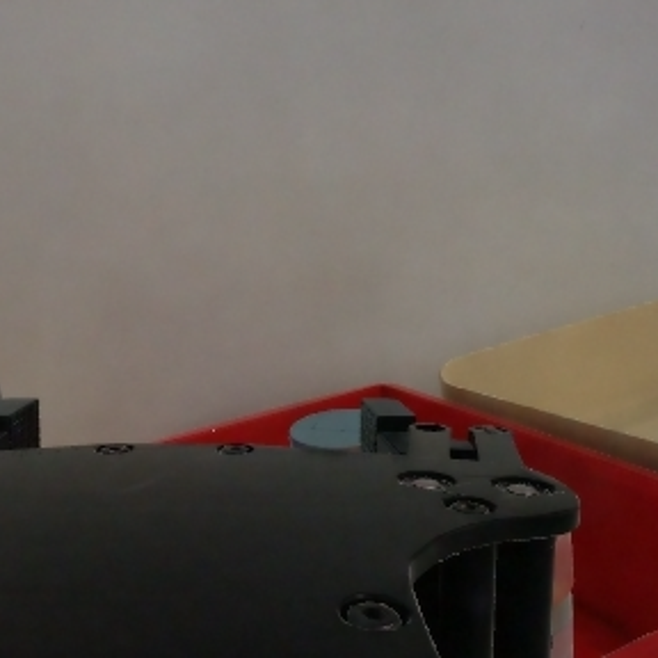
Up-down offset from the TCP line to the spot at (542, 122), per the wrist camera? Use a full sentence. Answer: In the wrist camera image, the vertical offset of the spot at (542, 122) from the gripper's pointing line is 14.6 centimeters up.
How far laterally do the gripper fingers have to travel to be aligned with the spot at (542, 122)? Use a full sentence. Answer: The off-center distance of the spot at (542, 122) from the gripper centerline is 22.4 centimeters right.
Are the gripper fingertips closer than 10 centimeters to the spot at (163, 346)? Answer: No.
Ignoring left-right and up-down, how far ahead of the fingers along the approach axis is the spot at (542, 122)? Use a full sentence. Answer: The gripper's remaining advance to be level with the spot at (542, 122) is 33.7 centimeters.
